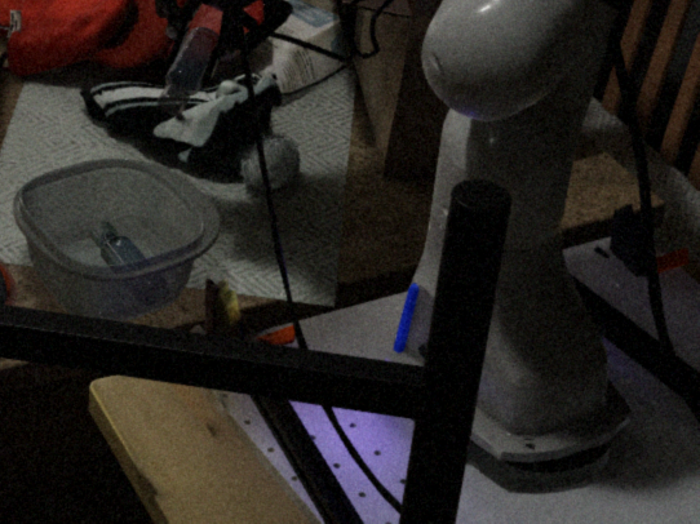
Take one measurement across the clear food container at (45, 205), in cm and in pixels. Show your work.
True size ≈ 17.8 cm
Edges: (33, 264), (213, 204)
Size in pixels = √((213 − 33)² + (264 − 204)²) = 190 px
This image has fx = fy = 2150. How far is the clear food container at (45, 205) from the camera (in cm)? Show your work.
Depth = focal length × true size ÷ size in pixels = 2150 × 17.8 ÷ 190 = 201.4 cm
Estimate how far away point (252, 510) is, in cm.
173.8
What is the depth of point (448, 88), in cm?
163.1
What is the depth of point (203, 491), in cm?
175.4
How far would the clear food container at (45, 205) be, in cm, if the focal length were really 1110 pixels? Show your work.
Depth = focal length × true size ÷ size in pixels = 1110 × 17.8 ÷ 190 = 104.0 cm
